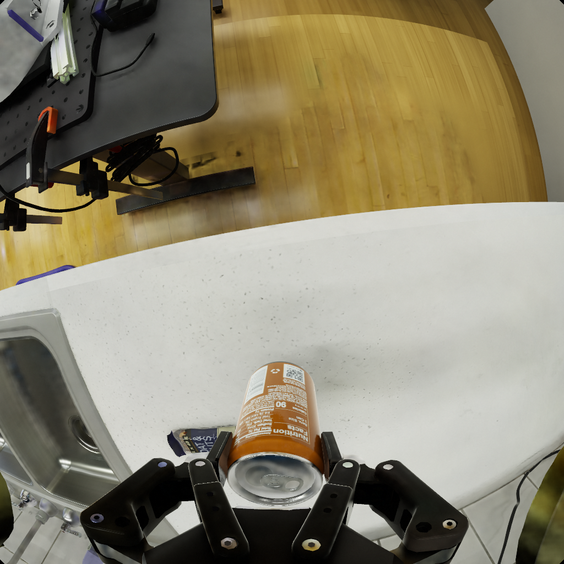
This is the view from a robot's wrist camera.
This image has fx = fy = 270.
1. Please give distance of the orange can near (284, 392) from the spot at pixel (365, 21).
165.5 cm.
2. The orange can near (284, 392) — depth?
17.0 cm.
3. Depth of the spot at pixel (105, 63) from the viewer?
20.5 cm.
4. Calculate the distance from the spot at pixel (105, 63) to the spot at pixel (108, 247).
107.0 cm.
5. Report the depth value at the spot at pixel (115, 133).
22.5 cm.
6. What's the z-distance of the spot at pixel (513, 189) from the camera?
107.2 cm.
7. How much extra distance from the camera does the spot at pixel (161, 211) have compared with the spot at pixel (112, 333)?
80.0 cm.
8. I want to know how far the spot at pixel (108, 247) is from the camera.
109.0 cm.
